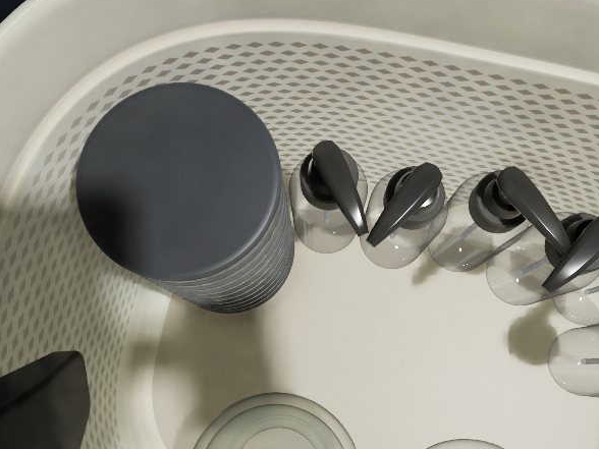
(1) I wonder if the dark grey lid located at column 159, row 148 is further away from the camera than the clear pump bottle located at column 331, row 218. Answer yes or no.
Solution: no
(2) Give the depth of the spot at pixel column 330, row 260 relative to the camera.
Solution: 447 mm
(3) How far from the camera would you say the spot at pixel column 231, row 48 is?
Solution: 310 mm
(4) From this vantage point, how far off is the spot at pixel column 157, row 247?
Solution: 270 mm
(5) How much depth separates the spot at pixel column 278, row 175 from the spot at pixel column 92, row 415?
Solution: 103 mm
